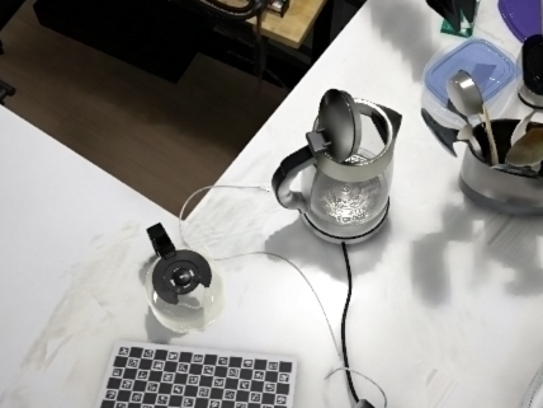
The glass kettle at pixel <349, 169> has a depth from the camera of 1.14 m.
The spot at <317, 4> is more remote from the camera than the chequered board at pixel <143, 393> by 0.65 m.
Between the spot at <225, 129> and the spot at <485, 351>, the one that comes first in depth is the spot at <485, 351>.
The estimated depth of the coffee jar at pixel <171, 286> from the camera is 1.21 m.
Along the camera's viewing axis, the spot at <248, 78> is 2.63 m out.
